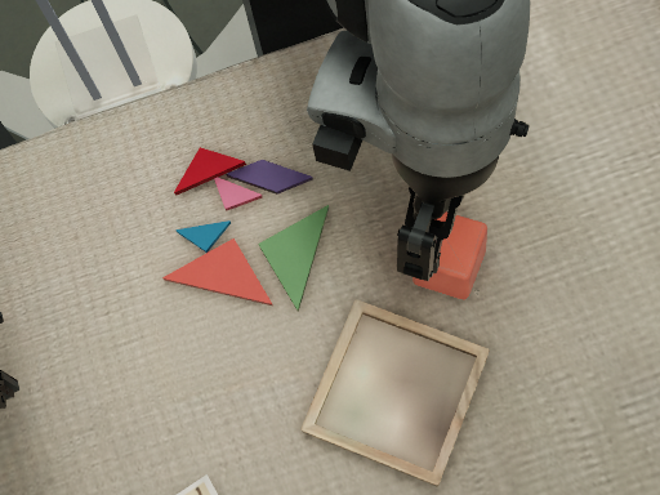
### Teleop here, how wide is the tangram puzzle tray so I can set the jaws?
It's about 12.1 cm across.

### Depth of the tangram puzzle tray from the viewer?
The camera is 86.8 cm from the tangram puzzle tray.

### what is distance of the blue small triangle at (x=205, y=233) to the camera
That's 92.5 cm.

